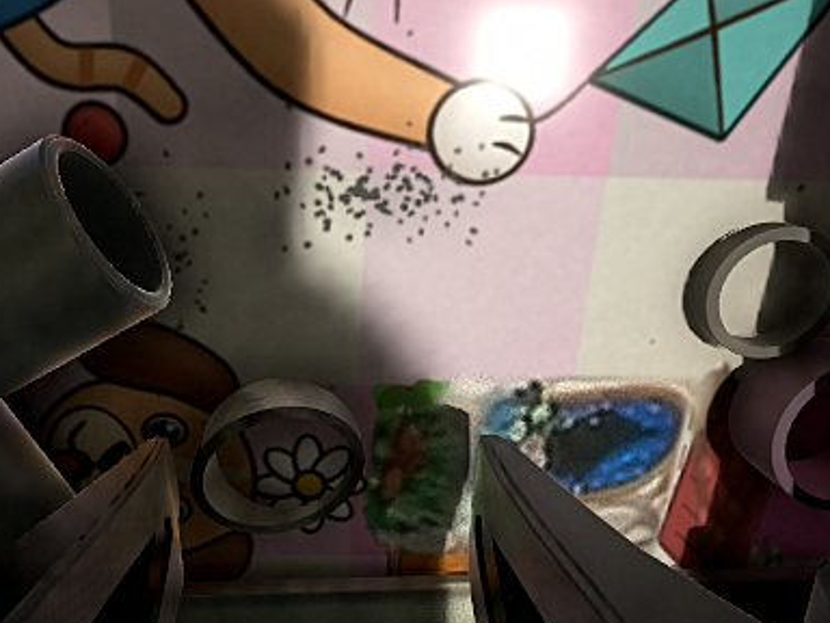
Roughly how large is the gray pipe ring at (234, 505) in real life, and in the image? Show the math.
Physical size ≈ 2.8 cm
Opposite edges: (197, 456), (365, 456)
Apparent size = 365 - 197 = 168 px
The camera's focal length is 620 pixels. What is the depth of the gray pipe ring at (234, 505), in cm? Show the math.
Depth = focal length · physical size / apparent size = 620 · 2.8 / 168 = 10.3 cm
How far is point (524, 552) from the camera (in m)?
0.07
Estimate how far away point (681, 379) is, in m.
0.11
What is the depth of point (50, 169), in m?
0.07
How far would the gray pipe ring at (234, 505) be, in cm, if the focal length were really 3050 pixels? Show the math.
Depth = focal length · physical size / apparent size = 3050 · 2.8 / 168 = 50.8 cm
